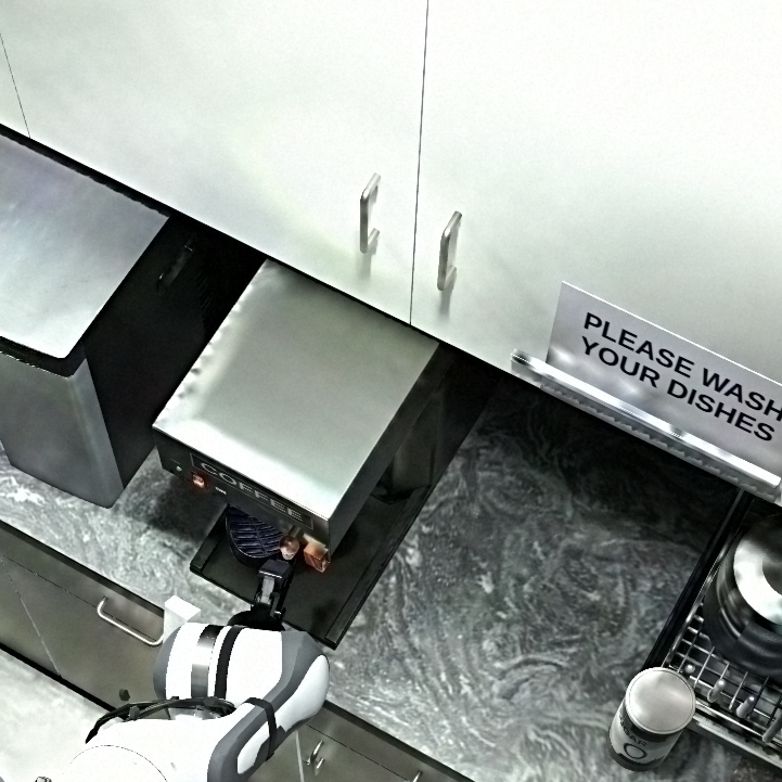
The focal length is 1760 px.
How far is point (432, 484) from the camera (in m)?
2.236
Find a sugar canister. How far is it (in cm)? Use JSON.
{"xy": [661, 700], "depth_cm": 197.3}
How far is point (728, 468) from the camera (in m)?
1.744
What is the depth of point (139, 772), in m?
1.604
